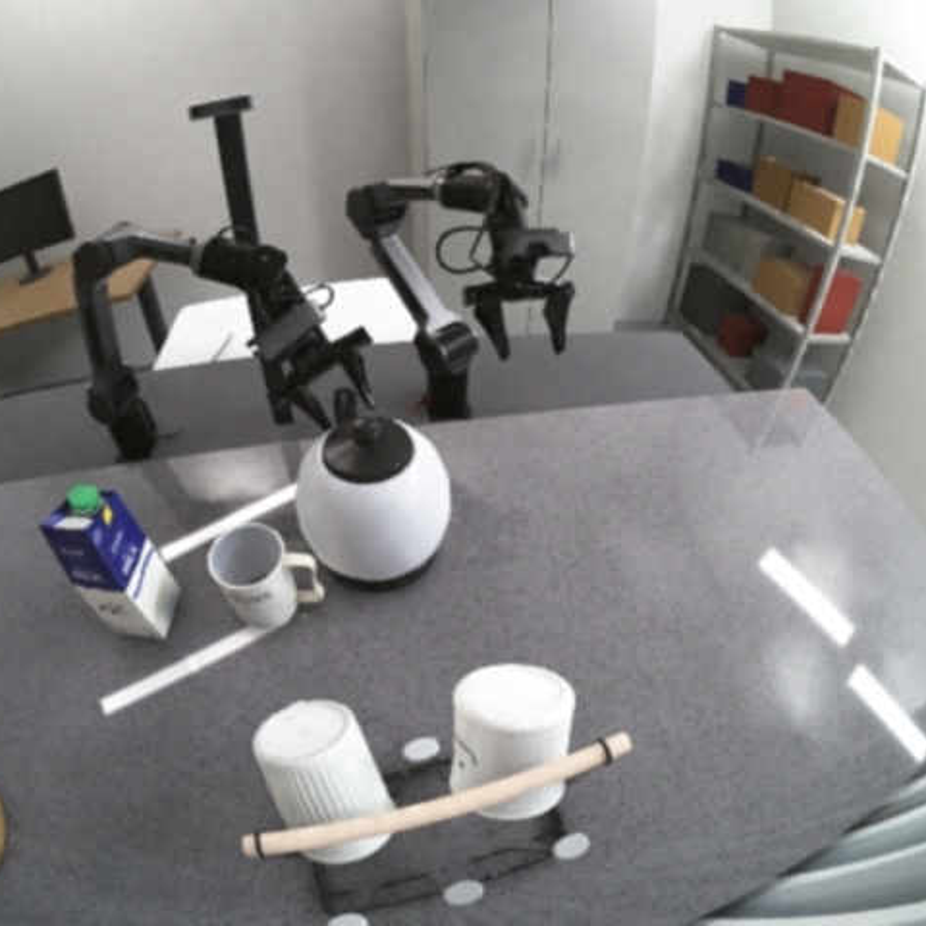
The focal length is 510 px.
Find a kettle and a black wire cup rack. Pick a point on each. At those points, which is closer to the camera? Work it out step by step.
Kettle: at (398, 541), depth ≈ 48.6 cm
Black wire cup rack: at (593, 757), depth ≈ 26.3 cm
Comparison: 26.3 < 48.6
Answer: black wire cup rack
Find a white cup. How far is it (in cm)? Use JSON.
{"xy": [261, 602], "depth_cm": 48.4}
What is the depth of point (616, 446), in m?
0.727
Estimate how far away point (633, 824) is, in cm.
35.5
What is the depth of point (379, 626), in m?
0.533
